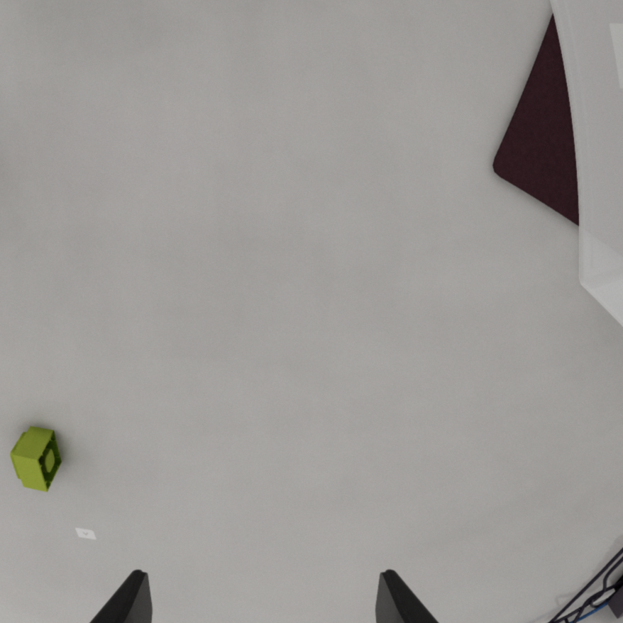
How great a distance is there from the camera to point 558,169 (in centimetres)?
22.3

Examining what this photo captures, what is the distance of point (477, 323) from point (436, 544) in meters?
0.226

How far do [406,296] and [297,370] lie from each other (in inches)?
3.01

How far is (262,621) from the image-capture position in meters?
0.401

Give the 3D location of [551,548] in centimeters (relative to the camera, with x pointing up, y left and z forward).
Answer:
(-26.1, -27.0, 40.2)

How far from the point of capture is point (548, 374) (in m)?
0.288

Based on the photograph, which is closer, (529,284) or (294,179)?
(294,179)

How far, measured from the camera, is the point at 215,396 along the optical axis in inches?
10.44

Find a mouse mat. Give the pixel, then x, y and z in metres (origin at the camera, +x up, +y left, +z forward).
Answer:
[536,144], at (0.090, -0.127, 0.216)

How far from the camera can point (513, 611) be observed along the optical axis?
470 millimetres

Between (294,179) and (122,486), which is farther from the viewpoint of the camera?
(122,486)

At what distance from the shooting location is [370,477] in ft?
1.015

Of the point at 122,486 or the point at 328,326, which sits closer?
the point at 328,326

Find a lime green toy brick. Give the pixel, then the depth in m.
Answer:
[40, 455], 0.243 m

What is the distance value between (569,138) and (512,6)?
3.16 inches

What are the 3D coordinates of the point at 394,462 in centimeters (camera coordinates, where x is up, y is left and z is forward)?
(-10.7, -6.0, 30.5)

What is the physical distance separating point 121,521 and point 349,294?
25.8cm

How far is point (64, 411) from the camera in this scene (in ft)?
0.859

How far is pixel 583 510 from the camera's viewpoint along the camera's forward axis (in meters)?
0.379
